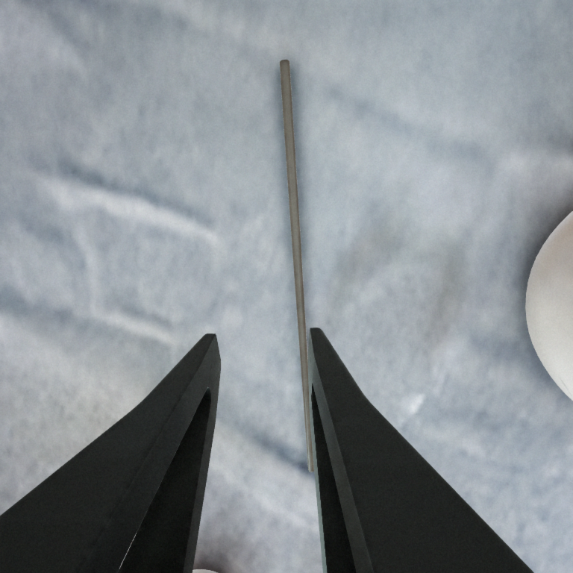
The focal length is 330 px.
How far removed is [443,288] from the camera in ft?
0.667

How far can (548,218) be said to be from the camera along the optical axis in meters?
0.196

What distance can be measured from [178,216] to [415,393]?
0.184m

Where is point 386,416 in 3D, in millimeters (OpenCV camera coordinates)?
(64, 83, 215)

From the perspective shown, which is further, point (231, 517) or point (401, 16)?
point (231, 517)

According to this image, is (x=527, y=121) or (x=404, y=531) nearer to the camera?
(x=404, y=531)

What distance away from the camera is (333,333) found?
20.9 centimetres

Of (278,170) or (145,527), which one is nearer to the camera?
(145,527)

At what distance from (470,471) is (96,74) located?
0.335 m

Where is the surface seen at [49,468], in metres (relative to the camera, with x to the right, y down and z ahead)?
(-0.160, 0.123, 0.227)

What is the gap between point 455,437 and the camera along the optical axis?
21.5 centimetres

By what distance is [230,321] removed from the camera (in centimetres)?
21.0

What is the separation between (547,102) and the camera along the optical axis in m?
0.188

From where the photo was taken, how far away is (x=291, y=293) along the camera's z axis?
207mm

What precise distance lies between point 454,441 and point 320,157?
19.7 centimetres

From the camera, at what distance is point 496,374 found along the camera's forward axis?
209 mm

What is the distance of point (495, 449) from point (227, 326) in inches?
7.45

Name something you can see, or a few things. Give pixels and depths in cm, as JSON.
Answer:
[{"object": "chopstick", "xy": [292, 192], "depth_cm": 19.3}]
